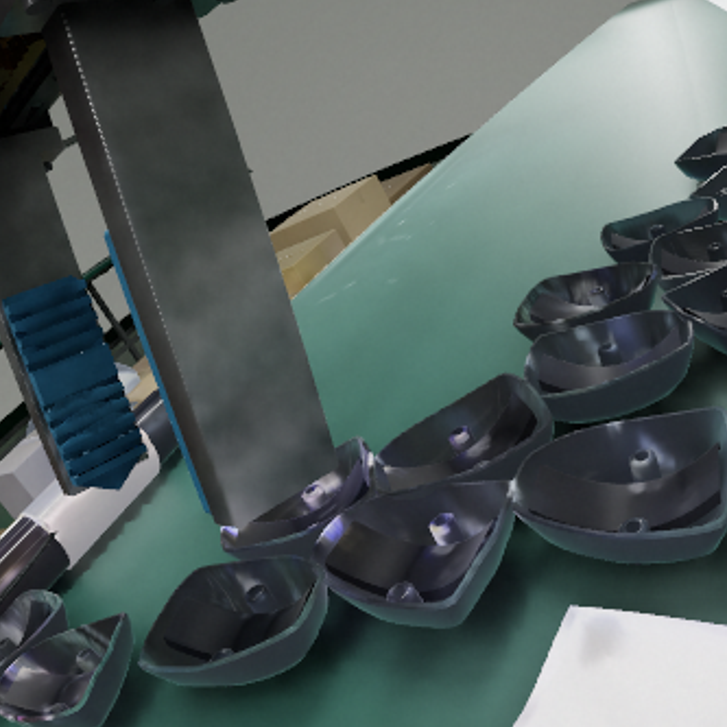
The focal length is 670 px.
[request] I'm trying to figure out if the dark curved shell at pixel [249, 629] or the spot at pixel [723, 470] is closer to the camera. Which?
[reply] The spot at pixel [723, 470]
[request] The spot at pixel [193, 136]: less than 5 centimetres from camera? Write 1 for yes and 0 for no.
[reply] 0
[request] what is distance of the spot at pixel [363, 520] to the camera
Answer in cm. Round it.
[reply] 15 centimetres
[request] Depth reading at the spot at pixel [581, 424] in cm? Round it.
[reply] 16 centimetres
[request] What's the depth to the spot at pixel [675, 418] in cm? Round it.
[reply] 13 centimetres
